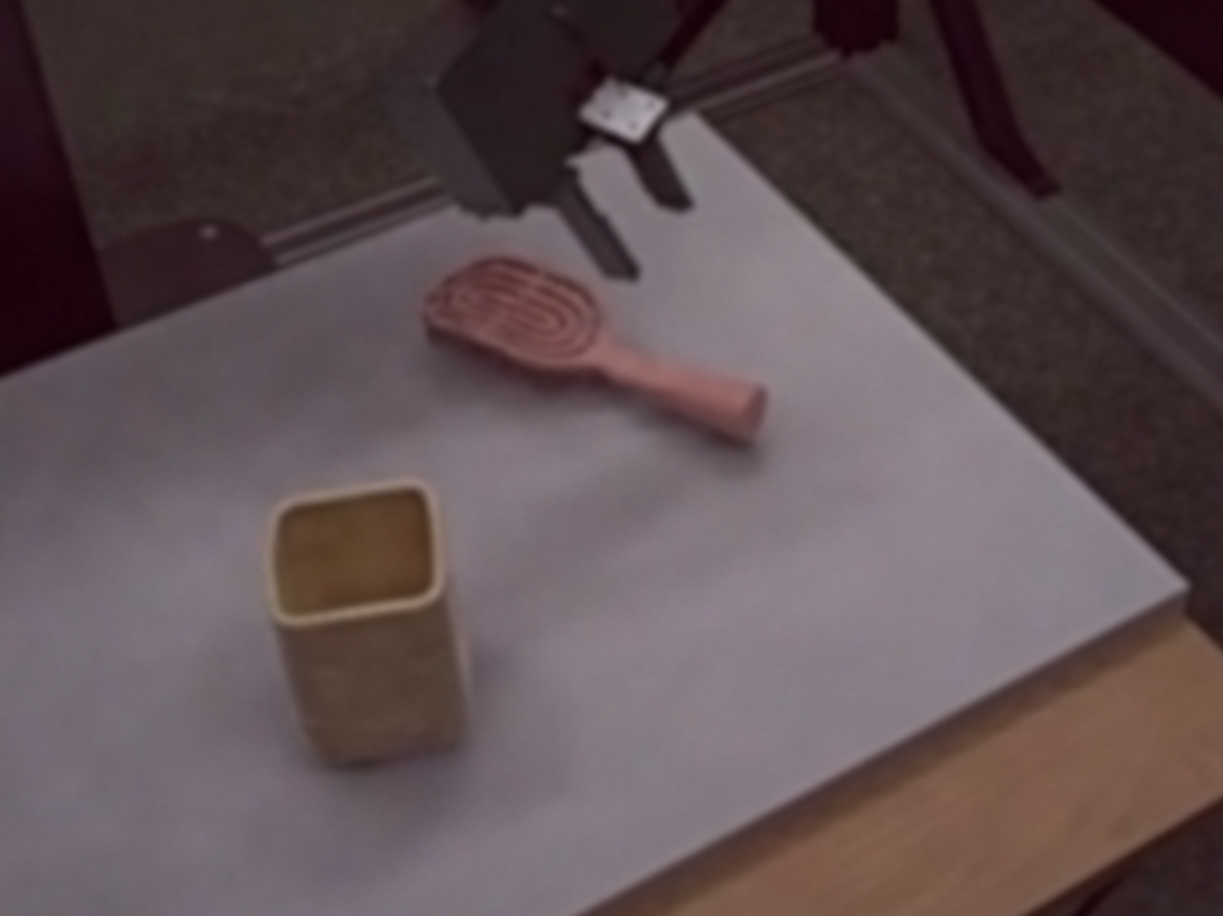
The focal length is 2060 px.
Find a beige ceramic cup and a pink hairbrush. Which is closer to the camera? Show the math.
Beige ceramic cup: pixel (340, 596), depth ≈ 103.2 cm
Pink hairbrush: pixel (509, 308), depth ≈ 120.8 cm
Comparison: 103.2 < 120.8
Answer: beige ceramic cup
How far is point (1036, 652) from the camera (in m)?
1.037
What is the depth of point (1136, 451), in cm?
201.3
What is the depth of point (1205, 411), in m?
2.051
